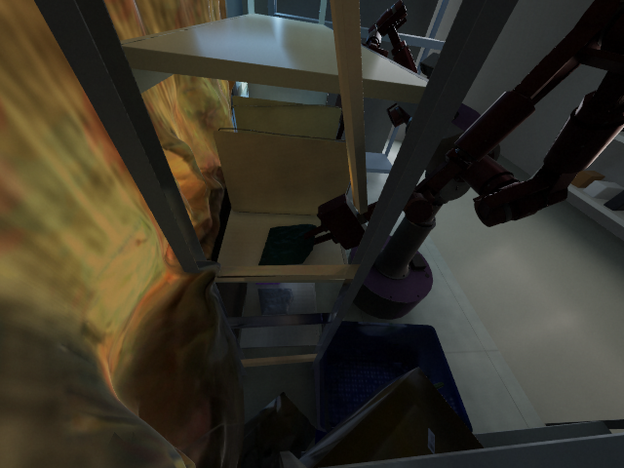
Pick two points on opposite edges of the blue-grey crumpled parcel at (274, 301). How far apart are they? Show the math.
Real span: about 17.1 cm
Endpoints: (259, 302), (292, 300)
Span in the image = sqrt((292 - 259)^2 + (302 - 300)^2) = 33 px
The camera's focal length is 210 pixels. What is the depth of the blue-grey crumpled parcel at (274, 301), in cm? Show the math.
Distance from the camera = focal length * real span / span in the image = 210 * 17.1 / 33 = 108.8 cm
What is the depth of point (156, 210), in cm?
32.6
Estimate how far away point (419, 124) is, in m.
0.31
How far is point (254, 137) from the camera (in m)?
0.55
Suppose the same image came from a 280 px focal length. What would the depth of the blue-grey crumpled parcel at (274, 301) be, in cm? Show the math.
Distance from the camera = focal length * real span / span in the image = 280 * 17.1 / 33 = 145.1 cm
